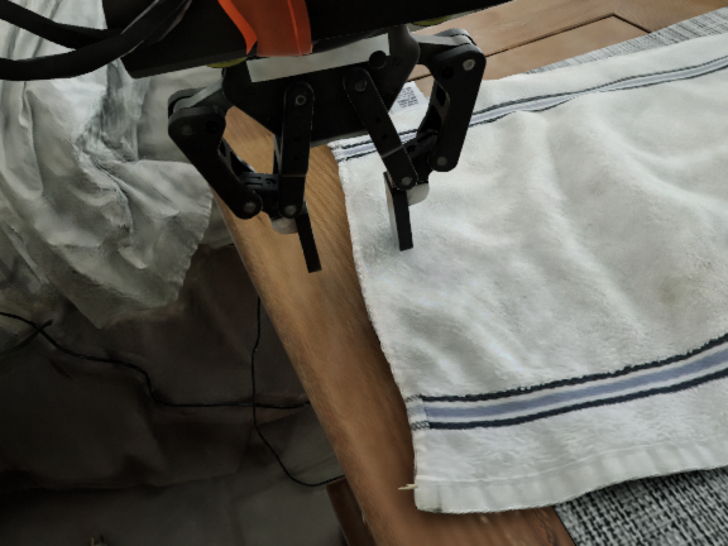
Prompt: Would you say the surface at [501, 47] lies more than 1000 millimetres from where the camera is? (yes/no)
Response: No.

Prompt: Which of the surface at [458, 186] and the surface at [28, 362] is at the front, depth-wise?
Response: The surface at [458, 186].

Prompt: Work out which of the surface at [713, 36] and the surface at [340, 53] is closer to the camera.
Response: The surface at [340, 53].

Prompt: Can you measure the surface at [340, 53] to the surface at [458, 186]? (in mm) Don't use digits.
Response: One hundred forty-one millimetres.

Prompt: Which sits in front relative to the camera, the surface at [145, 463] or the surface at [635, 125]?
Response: The surface at [635, 125].

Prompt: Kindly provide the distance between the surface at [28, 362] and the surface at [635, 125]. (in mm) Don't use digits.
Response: Seven hundred twenty-six millimetres.

